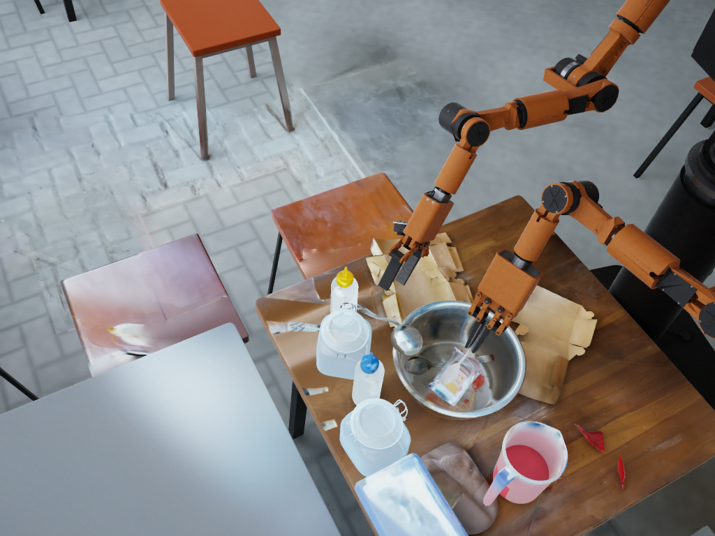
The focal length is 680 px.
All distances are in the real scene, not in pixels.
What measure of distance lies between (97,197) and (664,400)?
1.975 metres

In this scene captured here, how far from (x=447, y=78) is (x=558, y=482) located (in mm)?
2131

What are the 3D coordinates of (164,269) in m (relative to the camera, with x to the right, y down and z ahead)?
(-0.487, 0.004, 1.726)

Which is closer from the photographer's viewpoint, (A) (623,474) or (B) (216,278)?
(A) (623,474)

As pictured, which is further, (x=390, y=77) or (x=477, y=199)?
(x=390, y=77)

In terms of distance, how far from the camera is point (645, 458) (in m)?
1.320

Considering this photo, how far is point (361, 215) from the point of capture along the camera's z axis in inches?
73.85

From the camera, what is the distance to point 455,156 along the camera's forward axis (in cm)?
121.2

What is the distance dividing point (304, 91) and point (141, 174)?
0.787 m

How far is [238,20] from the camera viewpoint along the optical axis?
7.862ft

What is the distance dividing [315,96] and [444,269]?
1565 millimetres

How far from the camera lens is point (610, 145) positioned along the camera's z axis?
2.808m

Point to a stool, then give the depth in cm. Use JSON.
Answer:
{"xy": [223, 29], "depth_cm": 235.9}

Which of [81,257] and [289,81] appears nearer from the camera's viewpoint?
[81,257]

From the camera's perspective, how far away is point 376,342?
144.4cm

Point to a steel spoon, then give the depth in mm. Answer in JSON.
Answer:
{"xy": [422, 366], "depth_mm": 1407}

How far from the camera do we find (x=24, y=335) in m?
2.119

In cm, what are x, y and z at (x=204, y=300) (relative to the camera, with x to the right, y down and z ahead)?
(-37.4, 8.0, 167.7)

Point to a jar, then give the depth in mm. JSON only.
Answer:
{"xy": [364, 435], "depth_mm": 1196}

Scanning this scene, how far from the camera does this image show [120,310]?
1.644 metres
